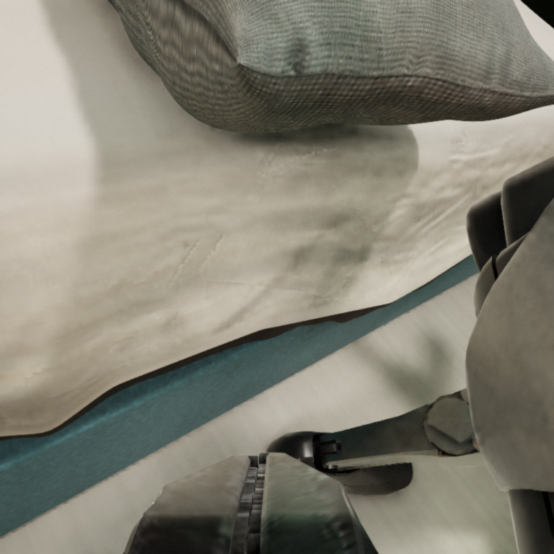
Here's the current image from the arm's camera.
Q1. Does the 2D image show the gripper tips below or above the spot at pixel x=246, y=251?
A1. Below

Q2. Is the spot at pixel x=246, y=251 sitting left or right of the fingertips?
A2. Left

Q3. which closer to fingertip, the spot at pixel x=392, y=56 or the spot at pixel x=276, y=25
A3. The spot at pixel x=276, y=25

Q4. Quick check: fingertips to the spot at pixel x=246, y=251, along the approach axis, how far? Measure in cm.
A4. 28.5 centimeters

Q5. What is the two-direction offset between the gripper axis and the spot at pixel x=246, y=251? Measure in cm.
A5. Left: 1.9 centimeters, down: 1.8 centimeters

